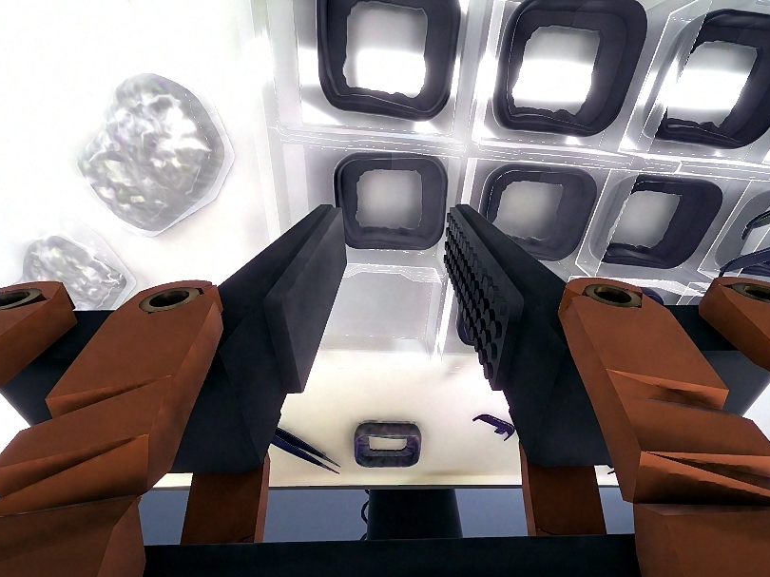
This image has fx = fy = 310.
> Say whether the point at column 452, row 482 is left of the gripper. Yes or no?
No.
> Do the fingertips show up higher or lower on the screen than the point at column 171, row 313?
Higher.
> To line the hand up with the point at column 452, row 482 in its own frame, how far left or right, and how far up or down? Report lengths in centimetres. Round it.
Right: 5 cm and down: 26 cm.
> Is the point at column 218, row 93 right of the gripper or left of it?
Left.
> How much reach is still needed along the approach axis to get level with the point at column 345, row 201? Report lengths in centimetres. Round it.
About 6 cm.
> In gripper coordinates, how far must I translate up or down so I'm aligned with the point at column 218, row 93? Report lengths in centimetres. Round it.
Up: 5 cm.
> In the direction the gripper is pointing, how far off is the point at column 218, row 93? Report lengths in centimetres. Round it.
About 6 cm.
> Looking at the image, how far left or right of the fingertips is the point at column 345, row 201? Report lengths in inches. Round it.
Left: 1 in.
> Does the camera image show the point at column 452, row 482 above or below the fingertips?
Below.
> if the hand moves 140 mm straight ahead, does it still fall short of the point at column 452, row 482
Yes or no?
No.
